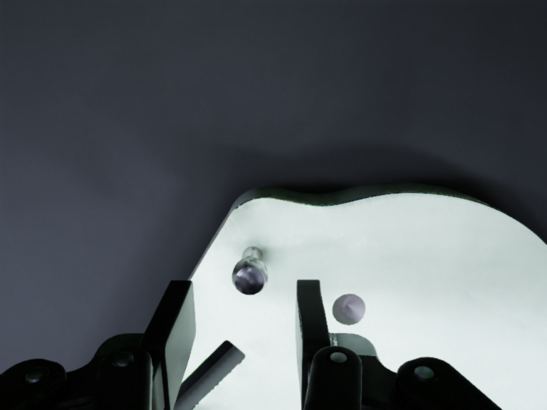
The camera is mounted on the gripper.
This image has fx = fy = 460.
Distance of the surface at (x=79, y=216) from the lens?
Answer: approximately 19.3 cm
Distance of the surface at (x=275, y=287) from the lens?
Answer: approximately 17.7 cm
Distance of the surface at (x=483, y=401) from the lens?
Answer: approximately 9.3 cm
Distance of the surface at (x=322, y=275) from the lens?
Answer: approximately 17.6 cm
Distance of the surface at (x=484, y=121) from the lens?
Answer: approximately 18.5 cm
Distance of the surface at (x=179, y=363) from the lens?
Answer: approximately 13.1 cm
